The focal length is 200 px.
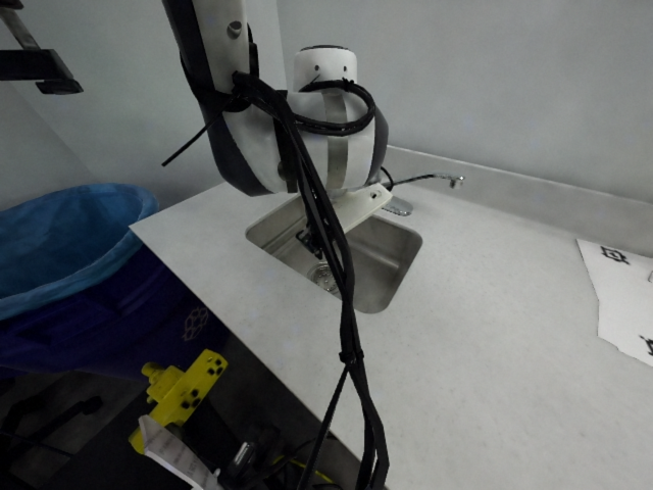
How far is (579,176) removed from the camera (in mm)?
418

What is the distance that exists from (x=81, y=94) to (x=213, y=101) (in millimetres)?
981

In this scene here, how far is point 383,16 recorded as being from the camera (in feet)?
1.493

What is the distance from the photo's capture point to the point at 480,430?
0.233 metres

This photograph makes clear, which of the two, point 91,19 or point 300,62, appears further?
point 91,19

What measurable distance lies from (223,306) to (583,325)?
0.600 meters

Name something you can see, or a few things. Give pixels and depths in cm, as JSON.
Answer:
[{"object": "faucet spout", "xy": [458, 180], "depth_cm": 37.7}]

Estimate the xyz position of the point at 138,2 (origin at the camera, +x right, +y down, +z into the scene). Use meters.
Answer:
(-0.515, -0.662, 0.535)

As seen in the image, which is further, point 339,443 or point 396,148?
point 339,443

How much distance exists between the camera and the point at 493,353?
0.953ft

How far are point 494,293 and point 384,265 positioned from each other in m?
0.273

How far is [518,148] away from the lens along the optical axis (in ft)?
1.469

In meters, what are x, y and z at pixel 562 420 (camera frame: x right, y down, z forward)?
(0.288, 0.214, 0.239)

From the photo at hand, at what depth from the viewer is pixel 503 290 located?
36.4 cm

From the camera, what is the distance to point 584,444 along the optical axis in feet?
0.735

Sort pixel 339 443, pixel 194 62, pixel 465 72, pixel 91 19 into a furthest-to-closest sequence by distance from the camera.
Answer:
pixel 339 443 > pixel 91 19 > pixel 465 72 > pixel 194 62

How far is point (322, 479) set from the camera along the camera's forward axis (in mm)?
765

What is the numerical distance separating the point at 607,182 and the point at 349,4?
0.696m
